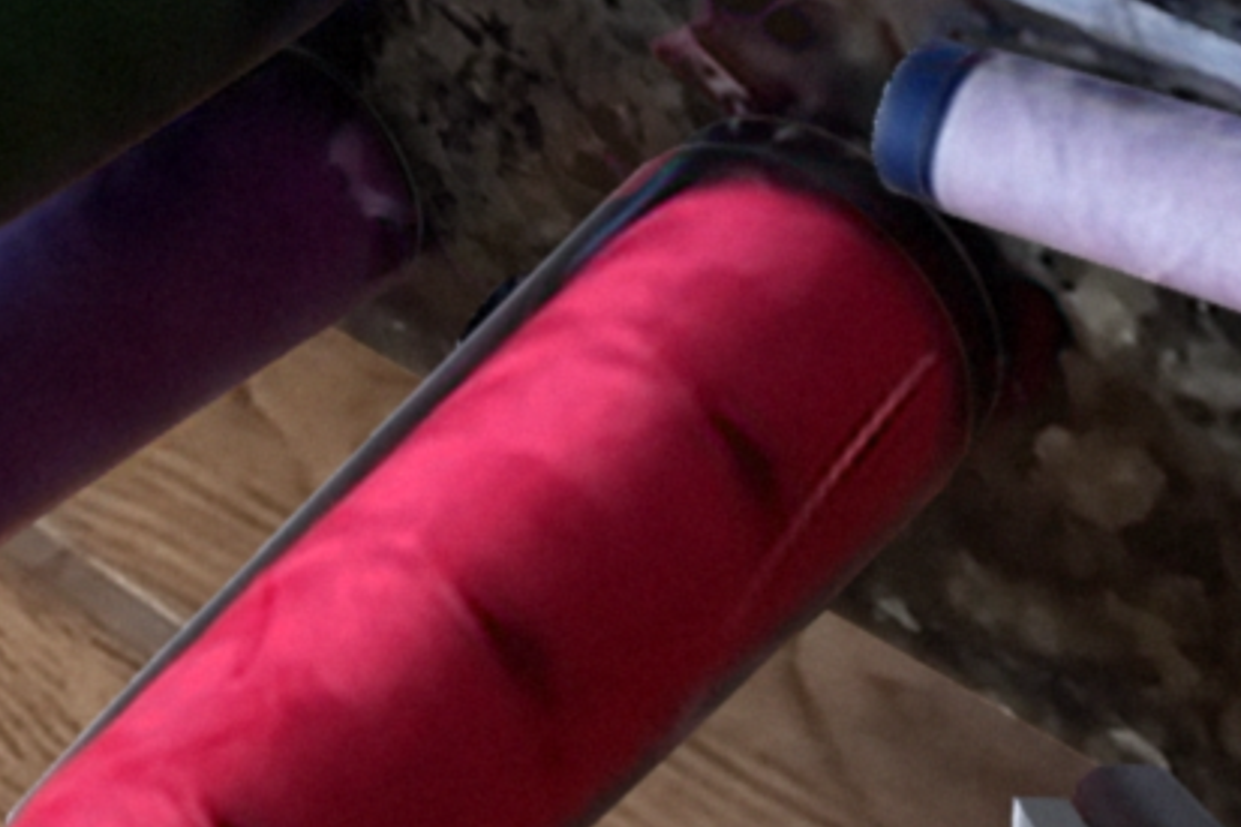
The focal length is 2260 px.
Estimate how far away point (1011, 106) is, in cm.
20.9
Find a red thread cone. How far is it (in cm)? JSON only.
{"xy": [253, 774], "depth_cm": 20.6}
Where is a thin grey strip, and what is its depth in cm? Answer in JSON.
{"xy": [1092, 16], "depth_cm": 20.6}
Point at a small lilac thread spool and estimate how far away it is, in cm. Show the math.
Location: (1194, 205)
Endpoints: (1142, 276), (1190, 102)
Size in the image = √((1190 − 1142)² + (276 − 102)²) = 180 px
Actual size ≈ 1.6 cm
Depth = focal length × actual size ÷ size in the image = 2260 × 1.6 ÷ 180 = 20.1 cm
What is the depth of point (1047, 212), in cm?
20.7
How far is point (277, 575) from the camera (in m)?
0.22
